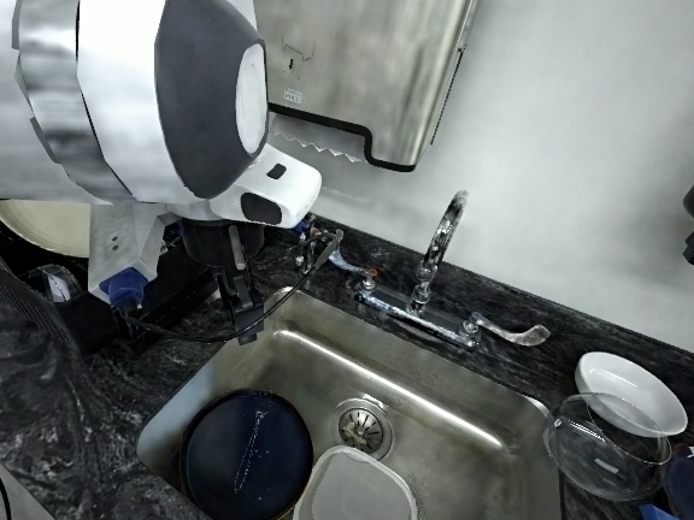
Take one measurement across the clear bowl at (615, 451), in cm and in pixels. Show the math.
Real size ≈ 13.3 cm
Opposite edges: (580, 487), (634, 405)
Apparent size = sqrt((634 - 580)^2 + (487 - 405)^2) = 98 px
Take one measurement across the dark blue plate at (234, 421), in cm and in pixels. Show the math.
Real size ≈ 22.0 cm
Opposite edges: (177, 453), (313, 453)
Apparent size = 313 - 177 = 136 px
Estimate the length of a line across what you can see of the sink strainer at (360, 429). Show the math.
Real size ≈ 8.4 cm
Opposite edges: (339, 421), (381, 438)
Apparent size = sqrt((381 - 339)^2 + (438 - 421)^2) = 45 px
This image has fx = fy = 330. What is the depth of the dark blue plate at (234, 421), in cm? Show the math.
Distance = focal length * real size / apparent size = 330 * 22.0 / 136 = 53.4 cm
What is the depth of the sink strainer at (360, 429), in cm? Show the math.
Distance = focal length * real size / apparent size = 330 * 8.4 / 45 = 61.6 cm
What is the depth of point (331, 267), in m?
0.758
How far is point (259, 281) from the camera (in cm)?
69.8
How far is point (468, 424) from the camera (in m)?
0.634
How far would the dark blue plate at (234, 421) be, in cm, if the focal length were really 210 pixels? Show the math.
Distance = focal length * real size / apparent size = 210 * 22.0 / 136 = 34.0 cm
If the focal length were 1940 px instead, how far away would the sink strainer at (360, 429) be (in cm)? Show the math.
Distance = focal length * real size / apparent size = 1940 * 8.4 / 45 = 362.1 cm
